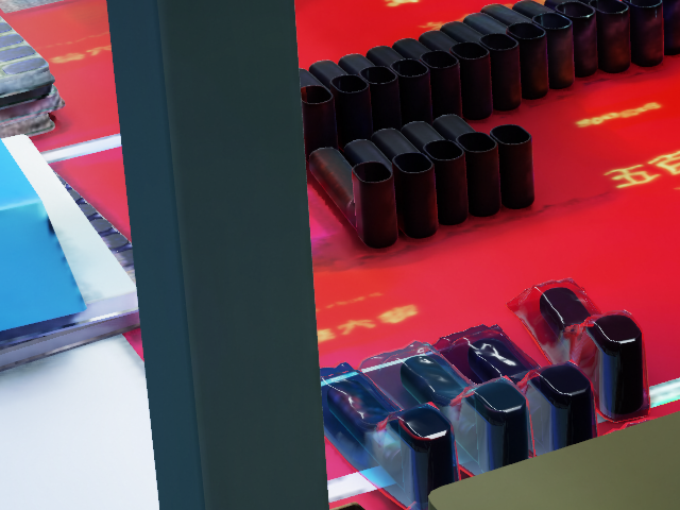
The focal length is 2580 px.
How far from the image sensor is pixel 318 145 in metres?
1.766

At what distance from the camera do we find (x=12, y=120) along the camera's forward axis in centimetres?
185.2

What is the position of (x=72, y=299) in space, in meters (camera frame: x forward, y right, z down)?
(1.553, -0.160, 0.026)

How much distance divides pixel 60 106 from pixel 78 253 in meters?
0.259

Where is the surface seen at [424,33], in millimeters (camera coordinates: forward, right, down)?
(1927, 63, -166)

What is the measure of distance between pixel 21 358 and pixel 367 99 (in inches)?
13.43

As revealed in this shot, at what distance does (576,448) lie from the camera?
1.984 ft

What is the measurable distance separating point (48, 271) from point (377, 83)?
36.2 centimetres

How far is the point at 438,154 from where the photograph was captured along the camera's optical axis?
5.541 ft

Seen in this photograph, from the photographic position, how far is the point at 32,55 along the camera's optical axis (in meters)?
1.859

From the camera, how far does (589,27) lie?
6.088 feet

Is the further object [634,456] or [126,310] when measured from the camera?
[126,310]

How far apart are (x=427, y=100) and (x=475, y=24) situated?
164mm

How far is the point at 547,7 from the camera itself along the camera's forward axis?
1954 millimetres

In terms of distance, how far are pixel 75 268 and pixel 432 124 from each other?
0.306 m

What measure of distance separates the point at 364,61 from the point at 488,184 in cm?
24.7

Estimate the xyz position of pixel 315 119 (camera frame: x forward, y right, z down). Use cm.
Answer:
(175.7, -1.7, -9.2)

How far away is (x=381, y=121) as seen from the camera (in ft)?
5.860

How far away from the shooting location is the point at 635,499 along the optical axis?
584mm
